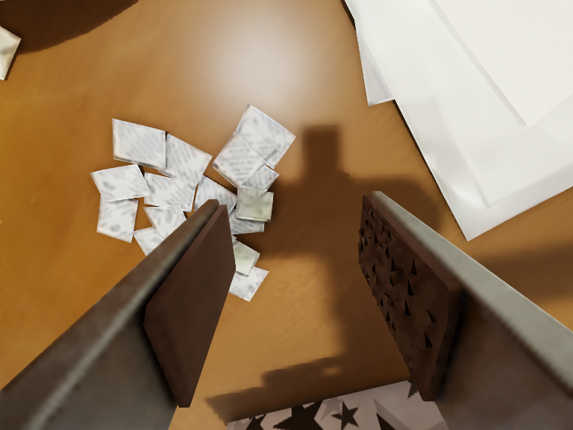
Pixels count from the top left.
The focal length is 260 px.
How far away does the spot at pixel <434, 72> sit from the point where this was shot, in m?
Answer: Around 0.166 m
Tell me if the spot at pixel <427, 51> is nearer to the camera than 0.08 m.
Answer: No
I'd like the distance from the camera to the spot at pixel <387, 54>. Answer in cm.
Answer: Around 16.2 cm
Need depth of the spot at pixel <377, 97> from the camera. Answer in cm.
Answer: Around 17.8 cm
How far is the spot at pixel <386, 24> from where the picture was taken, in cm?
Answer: Around 15.6 cm
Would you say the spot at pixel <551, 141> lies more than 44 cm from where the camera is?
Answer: No
